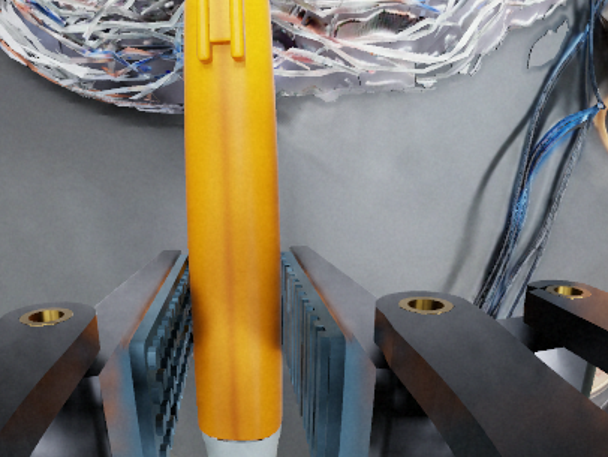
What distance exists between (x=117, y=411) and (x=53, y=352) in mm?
15

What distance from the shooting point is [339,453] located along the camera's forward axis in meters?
0.058

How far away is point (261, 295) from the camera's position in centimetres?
9.8

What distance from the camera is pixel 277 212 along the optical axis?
0.101 metres

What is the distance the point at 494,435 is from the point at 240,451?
3.72 inches

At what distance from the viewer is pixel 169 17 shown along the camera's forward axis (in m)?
0.143

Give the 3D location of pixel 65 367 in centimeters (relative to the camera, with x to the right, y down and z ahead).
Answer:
(-2.0, 1.2, 3.4)

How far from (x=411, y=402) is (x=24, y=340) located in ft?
0.123

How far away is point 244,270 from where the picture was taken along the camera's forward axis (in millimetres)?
96

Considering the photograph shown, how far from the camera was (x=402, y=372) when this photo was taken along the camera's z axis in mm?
39

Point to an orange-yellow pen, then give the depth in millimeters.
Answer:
(235, 342), 98 millimeters

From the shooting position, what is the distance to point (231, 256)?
0.096m

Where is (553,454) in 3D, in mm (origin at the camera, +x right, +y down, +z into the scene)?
(14, 12, 21)

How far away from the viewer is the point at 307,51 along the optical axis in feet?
0.524
